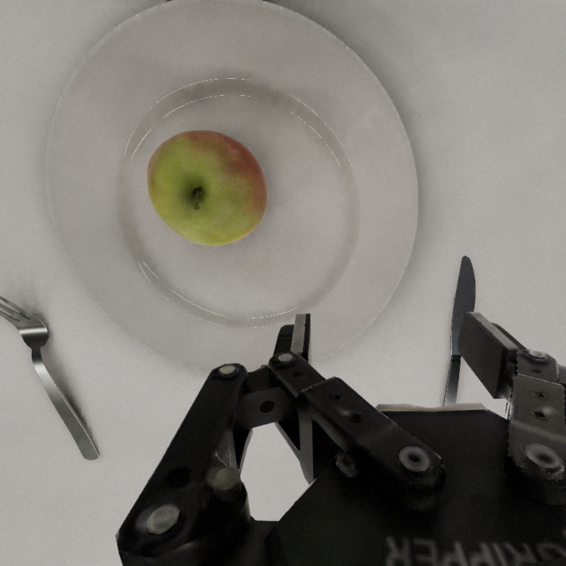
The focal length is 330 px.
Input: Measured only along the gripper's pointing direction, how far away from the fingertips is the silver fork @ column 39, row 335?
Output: approximately 11 centimeters
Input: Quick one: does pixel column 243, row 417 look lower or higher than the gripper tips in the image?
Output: lower
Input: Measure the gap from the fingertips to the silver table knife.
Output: approximately 14 centimeters
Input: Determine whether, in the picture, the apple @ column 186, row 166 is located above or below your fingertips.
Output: above
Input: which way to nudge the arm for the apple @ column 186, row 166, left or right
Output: left
